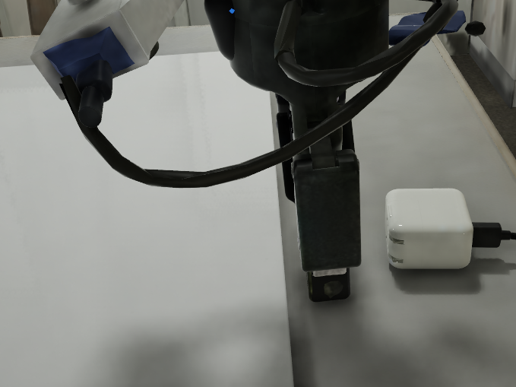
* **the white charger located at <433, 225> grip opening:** 47 millimeters.
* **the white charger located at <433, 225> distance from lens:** 359 millimeters.
